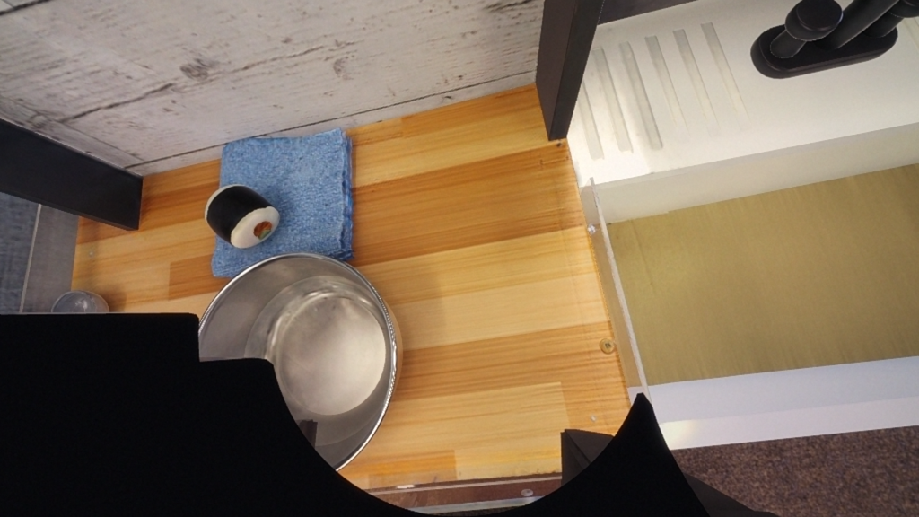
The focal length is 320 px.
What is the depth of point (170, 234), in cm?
24.7
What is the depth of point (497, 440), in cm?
18.5
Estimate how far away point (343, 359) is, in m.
0.206
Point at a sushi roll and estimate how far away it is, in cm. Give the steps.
Pixel: (240, 216)
Opposite edges: (219, 236), (261, 195)
Size in the image = √((261 - 219)² + (236 - 195)²) = 59 px
Physical size ≈ 3.5 cm
Depth = focal length × physical size / size in the image = 320 × 3.5 / 59 = 19.0 cm
